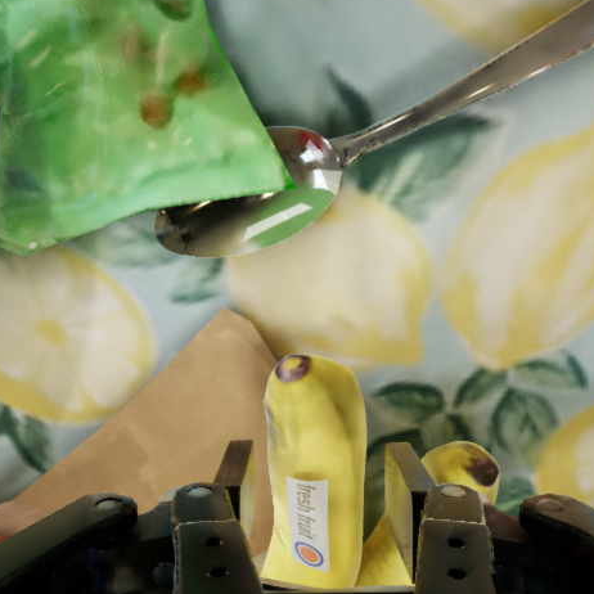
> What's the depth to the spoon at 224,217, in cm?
18.9 cm
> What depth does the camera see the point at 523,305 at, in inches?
8.1 in
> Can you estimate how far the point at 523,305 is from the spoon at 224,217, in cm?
11.2 cm
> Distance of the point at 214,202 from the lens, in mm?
187 mm
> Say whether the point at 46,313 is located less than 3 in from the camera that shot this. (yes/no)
no
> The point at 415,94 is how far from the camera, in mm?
176 mm
